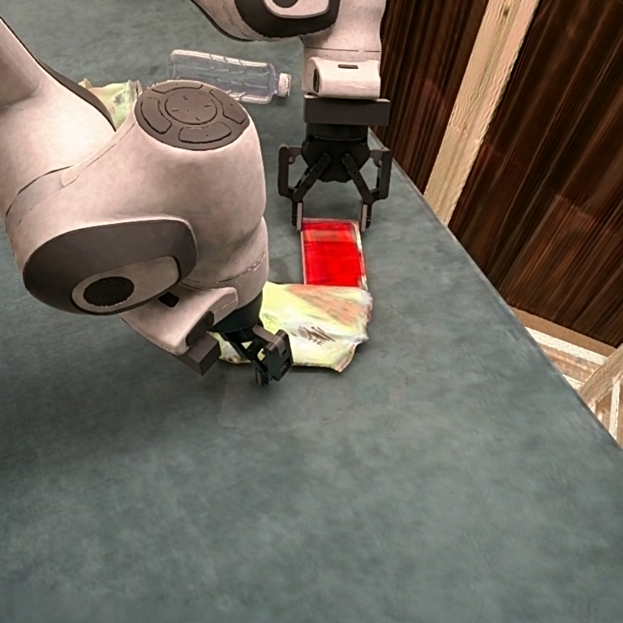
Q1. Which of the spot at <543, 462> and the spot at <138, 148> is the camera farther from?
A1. The more distant is the spot at <543, 462>.

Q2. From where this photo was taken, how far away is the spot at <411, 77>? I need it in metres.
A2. Roughly 1.222 metres.

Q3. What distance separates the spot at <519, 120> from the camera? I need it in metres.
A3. Somewhere near 1.071 metres.

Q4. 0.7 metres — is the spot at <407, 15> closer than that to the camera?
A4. no

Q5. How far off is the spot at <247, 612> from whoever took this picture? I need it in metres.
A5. It's about 0.528 metres away.

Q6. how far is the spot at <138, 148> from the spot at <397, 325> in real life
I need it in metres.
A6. roughly 0.421 metres

